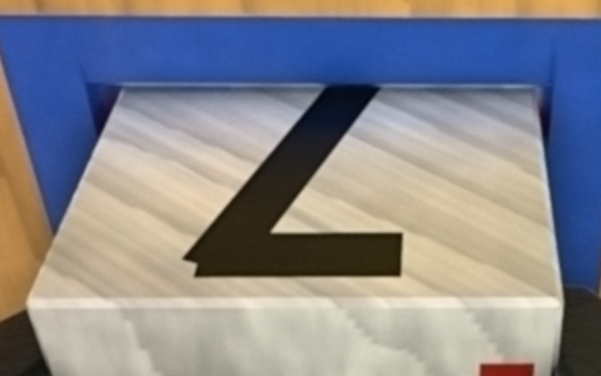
10 centimetres: is the point at x=563, y=137 farther than that from the camera? Return a boolean.
False

Where along the depth axis is the point at x=437, y=79, counting from the camera (centimetres)?
7.0

Looking at this photo, what's the depth of the point at x=263, y=61 (centimetres)?
7.1

What's the depth of the point at x=456, y=227 in this frame (centimetres)?
6.0

The point at x=126, y=141: more than 10 centimetres from the lens or not? Return a boolean.
False

Find the depth of the point at x=248, y=15. [centimetres]
6.9

